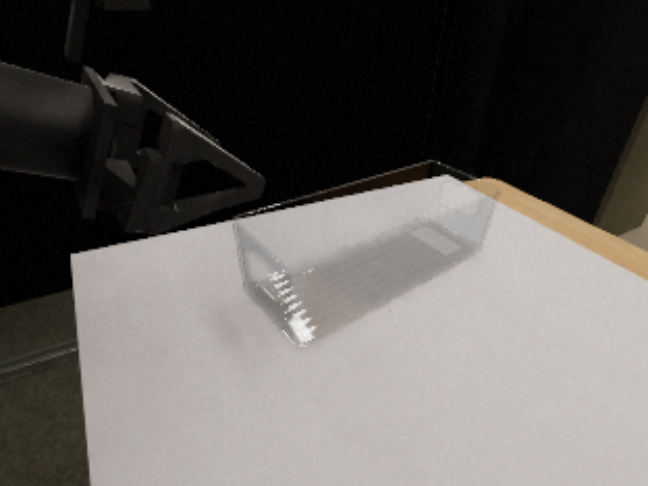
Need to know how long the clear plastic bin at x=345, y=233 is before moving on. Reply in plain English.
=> Somewhere around 252 mm.
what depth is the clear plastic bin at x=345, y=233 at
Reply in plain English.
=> 424 mm or so.
